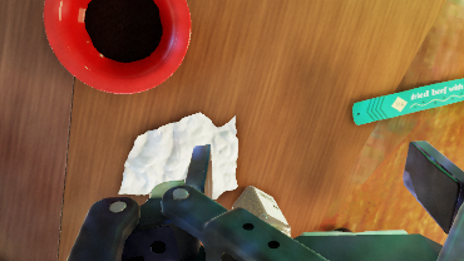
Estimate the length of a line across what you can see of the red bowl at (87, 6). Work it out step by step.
Actual span ≈ 14.6 cm
Opposite edges: (44, 20), (190, 20)
Span in the image = 190 - 44 = 146 px
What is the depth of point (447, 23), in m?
0.494
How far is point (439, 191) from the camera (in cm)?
13.5
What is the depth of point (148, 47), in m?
0.422
